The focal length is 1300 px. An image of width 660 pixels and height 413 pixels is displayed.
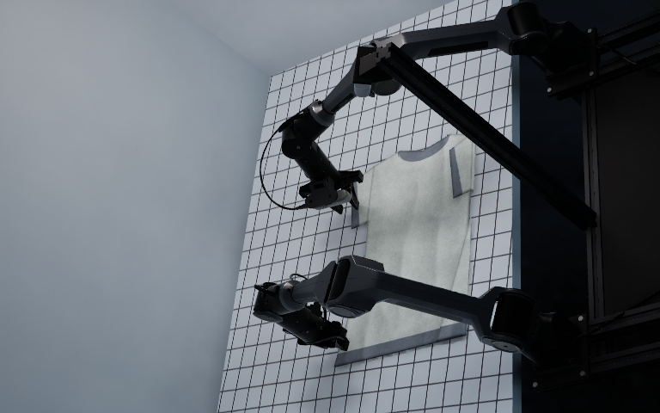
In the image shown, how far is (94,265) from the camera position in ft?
8.64

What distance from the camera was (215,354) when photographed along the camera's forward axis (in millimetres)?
2840

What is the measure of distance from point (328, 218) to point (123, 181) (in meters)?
0.45

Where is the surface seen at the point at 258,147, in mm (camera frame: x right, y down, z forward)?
(-172, -141, 3116)

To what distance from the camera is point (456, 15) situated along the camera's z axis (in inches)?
112.47

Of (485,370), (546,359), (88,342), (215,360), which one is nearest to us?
(546,359)

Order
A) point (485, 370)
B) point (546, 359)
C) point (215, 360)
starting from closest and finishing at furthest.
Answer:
point (546, 359) < point (485, 370) < point (215, 360)

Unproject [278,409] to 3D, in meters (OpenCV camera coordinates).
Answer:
(-0.105, 0.419, 2.679)

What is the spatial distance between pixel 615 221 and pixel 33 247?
110.7 cm

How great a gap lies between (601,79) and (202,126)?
939mm

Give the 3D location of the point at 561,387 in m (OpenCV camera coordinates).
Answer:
(0.405, 0.317, 2.277)

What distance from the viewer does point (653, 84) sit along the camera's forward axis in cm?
244.1

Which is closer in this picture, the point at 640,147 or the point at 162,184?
the point at 640,147

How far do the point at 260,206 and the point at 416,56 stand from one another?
705 mm

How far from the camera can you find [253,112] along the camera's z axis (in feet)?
10.29

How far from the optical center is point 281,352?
108.29 inches

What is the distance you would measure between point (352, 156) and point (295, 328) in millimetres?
531

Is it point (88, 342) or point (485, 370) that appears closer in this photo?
point (485, 370)

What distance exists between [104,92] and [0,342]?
62.2 cm

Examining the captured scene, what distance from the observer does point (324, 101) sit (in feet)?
8.41

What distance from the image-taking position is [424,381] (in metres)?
2.45

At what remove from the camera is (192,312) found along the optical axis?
9.242 feet

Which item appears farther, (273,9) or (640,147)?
(273,9)
